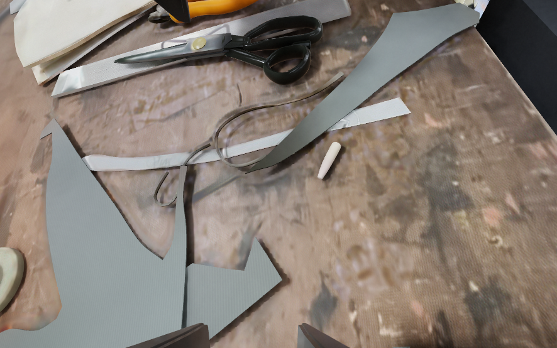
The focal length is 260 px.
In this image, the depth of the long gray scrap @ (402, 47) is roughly 250 mm.
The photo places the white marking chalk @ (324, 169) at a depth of 217 mm.
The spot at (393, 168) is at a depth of 213 mm.
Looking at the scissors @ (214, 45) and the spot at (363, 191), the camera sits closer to the spot at (363, 191).
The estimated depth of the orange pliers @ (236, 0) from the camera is 313 mm.
